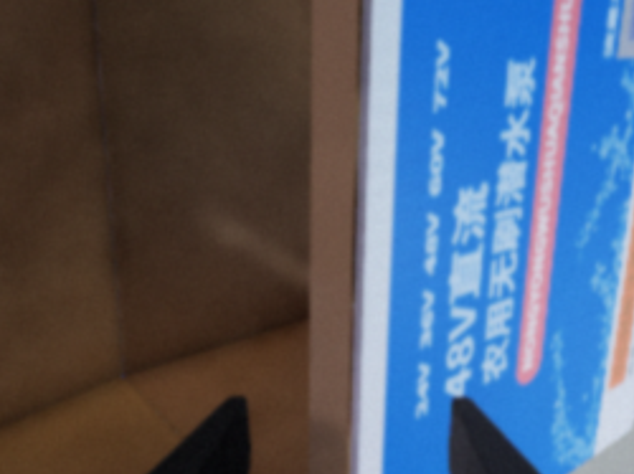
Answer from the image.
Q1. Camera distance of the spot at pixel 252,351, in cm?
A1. 42.1 cm

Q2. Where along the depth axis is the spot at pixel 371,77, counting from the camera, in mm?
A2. 155 mm

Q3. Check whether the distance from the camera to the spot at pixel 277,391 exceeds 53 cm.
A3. nope

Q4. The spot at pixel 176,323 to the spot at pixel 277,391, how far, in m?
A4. 0.084 m

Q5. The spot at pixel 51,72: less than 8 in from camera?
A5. nope

